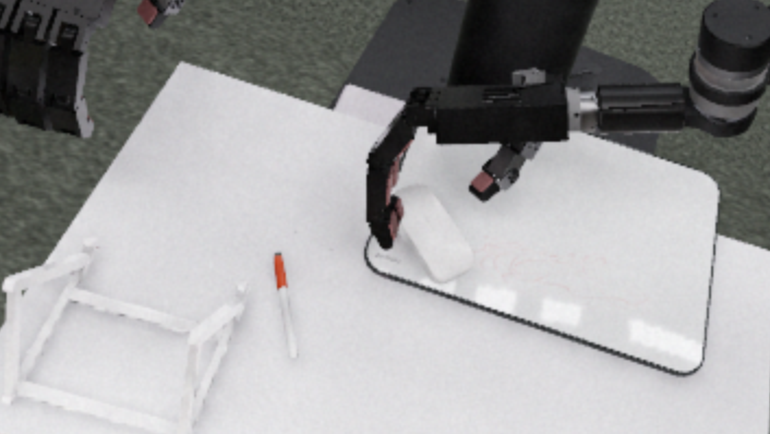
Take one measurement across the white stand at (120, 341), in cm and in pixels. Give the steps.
Physical size ≈ 20.8 cm
Endpoints: (6, 308), (217, 370)
Size in the image = √((217 - 6)² + (370 - 308)²) = 220 px
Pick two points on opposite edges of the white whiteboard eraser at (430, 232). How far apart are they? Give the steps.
Physical size ≈ 12.4 cm
Endpoints: (401, 189), (459, 276)
Size in the image = √((459 - 401)² + (276 - 189)²) = 105 px
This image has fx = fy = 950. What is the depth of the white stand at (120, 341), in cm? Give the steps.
Distance from the camera = focal length · physical size / size in the image = 950 · 20.8 / 220 = 89.8 cm
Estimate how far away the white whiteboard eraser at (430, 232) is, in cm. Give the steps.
Distance from the camera = focal length · physical size / size in the image = 950 · 12.4 / 105 = 112.2 cm
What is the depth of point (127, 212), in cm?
105.6
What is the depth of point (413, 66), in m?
1.65
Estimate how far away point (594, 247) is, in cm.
112.8
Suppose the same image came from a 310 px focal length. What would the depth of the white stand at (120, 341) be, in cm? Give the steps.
Distance from the camera = focal length · physical size / size in the image = 310 · 20.8 / 220 = 29.3 cm
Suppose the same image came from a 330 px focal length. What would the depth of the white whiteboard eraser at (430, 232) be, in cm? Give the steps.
Distance from the camera = focal length · physical size / size in the image = 330 · 12.4 / 105 = 39.0 cm
